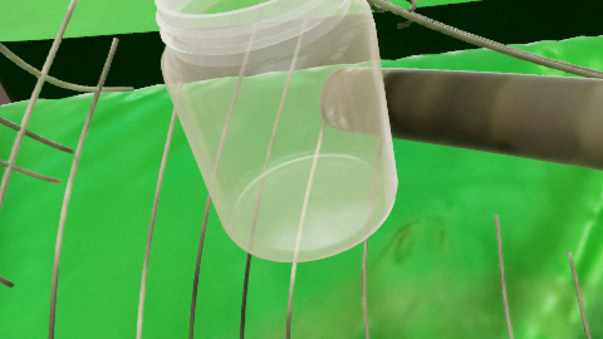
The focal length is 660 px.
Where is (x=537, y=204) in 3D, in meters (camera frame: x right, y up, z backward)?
(0.100, -0.015, -0.290)

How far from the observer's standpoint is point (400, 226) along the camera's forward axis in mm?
284

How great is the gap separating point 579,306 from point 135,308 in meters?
0.169

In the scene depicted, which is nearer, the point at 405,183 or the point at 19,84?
the point at 405,183

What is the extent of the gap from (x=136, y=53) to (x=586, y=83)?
0.282 meters

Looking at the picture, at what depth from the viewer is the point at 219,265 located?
0.899ft

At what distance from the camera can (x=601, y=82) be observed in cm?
16.5

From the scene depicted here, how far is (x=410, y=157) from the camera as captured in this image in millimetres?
308

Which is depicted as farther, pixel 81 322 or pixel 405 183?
pixel 405 183

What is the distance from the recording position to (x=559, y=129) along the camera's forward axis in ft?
0.544

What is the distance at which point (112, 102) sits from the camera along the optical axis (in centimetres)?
33.9

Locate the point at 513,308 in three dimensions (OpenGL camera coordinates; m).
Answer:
(0.081, -0.054, -0.258)

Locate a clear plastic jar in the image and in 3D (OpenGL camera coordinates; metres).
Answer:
(263, 146), at (-0.009, 0.005, -0.155)

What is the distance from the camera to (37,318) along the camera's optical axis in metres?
0.260

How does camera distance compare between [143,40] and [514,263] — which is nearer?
[514,263]

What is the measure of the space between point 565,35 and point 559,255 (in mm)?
191

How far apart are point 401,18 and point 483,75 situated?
21.1cm

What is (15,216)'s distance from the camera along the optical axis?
11.52 inches
